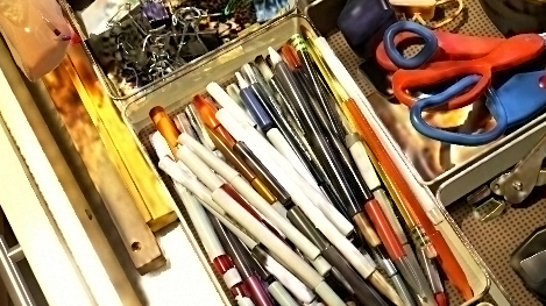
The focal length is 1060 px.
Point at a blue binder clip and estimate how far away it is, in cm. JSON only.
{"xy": [263, 9], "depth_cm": 76.3}
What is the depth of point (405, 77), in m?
0.71
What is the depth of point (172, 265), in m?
0.72
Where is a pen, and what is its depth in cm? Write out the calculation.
Location: (314, 86)
Edges: (295, 35), (338, 134)
Span in the image = √((338 − 295)² + (134 − 35)²) = 108 px
Real span ≈ 7.6 cm
Distance = focal length × real span ÷ span in the image = 1060 × 7.6 ÷ 108 = 74.6 cm
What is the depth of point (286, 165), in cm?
69.6
